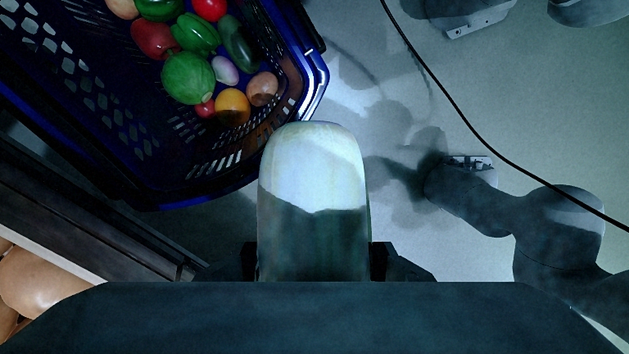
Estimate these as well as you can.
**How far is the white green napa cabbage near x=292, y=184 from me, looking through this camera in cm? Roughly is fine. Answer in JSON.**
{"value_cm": 12}

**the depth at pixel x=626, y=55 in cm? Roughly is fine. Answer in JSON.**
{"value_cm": 71}

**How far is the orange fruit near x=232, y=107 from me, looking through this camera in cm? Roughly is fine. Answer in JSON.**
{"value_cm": 55}

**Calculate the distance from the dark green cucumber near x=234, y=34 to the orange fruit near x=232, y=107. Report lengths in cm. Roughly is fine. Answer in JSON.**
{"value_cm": 14}

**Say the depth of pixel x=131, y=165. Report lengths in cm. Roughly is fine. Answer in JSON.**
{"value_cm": 33}

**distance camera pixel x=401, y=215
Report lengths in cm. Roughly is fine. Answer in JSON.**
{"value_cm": 81}

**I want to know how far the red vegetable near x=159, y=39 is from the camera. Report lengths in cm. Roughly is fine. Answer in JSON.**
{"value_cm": 49}

